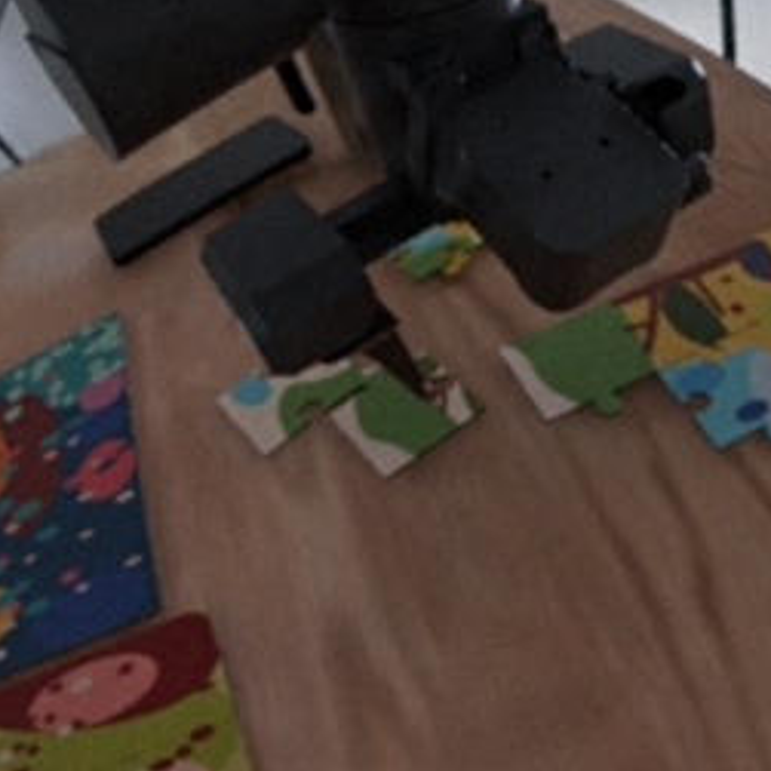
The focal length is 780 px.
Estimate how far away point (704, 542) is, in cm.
28.0
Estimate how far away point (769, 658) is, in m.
0.244
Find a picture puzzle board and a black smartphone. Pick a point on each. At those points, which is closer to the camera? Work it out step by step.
Picture puzzle board: at (29, 471), depth ≈ 42.6 cm
Black smartphone: at (210, 170), depth ≈ 55.8 cm
Depths: 42.6 < 55.8
Closer to the camera: picture puzzle board
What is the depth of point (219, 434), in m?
0.399
